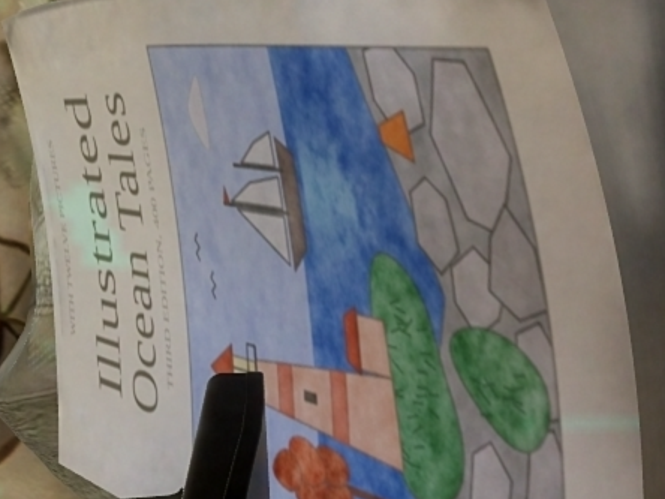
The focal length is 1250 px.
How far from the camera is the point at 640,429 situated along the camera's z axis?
0.603ft

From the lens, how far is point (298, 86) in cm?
22.8

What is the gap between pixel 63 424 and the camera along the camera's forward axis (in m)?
0.343

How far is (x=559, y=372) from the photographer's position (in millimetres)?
194

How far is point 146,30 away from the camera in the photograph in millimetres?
270

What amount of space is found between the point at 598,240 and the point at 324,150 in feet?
0.216

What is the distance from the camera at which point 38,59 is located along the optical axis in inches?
12.36

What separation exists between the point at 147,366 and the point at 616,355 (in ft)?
0.486

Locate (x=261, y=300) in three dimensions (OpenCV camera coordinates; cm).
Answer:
(-1.5, 1.1, 25.9)

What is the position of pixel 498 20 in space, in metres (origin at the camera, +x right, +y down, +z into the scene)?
(0.023, -0.032, 0.172)

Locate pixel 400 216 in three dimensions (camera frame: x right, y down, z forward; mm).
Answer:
(12, -6, 215)

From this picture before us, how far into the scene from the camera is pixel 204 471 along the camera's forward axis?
130mm

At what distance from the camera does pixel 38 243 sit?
39.6 cm

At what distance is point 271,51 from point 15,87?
197 millimetres

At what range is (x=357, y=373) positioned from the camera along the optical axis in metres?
0.237
